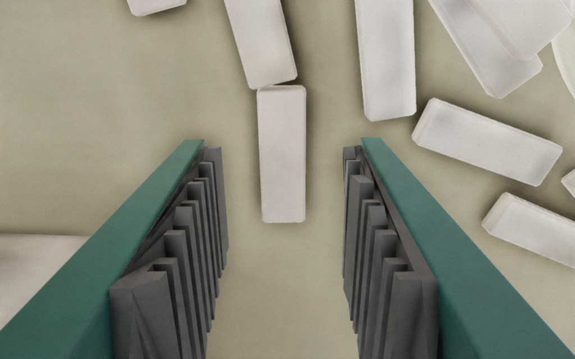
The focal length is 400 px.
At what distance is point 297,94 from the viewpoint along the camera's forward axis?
0.083 m

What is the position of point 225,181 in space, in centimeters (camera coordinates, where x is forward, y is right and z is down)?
(9.7, -1.5, 0.0)

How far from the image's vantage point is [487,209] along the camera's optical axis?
101 mm

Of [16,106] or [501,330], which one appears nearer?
[501,330]

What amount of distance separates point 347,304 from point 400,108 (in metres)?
0.059

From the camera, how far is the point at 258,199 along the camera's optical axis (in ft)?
0.326

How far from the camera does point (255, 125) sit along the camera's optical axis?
0.300 ft

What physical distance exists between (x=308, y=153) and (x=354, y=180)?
3.5 centimetres

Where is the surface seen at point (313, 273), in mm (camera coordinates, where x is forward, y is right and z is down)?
(109, 7, 26)

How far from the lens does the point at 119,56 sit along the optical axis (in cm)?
8.5

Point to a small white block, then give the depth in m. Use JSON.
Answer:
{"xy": [281, 124], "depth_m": 0.086}

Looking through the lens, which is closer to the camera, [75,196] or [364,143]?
[364,143]

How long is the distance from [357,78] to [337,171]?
0.023 meters

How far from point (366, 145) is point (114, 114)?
5.7cm

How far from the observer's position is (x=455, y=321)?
33 mm

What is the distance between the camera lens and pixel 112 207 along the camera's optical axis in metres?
0.100

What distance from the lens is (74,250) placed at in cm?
9.7
